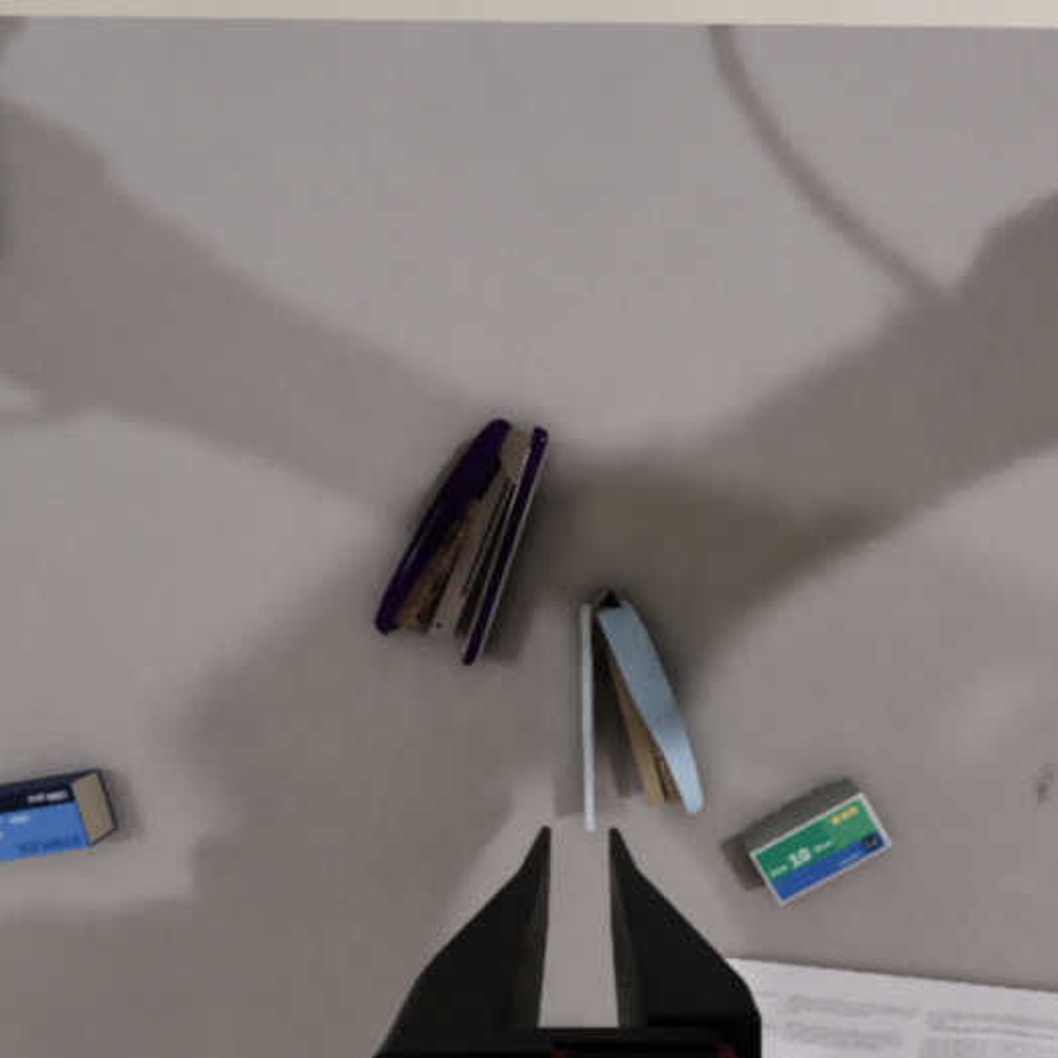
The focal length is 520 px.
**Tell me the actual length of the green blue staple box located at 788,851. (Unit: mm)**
53

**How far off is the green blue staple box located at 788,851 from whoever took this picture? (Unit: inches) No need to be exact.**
8

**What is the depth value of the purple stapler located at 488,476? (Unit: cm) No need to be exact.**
19

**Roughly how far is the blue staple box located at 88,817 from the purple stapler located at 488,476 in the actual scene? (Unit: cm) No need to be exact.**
22

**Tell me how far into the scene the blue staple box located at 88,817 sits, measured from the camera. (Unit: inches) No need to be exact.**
8

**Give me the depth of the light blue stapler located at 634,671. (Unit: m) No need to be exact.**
0.20

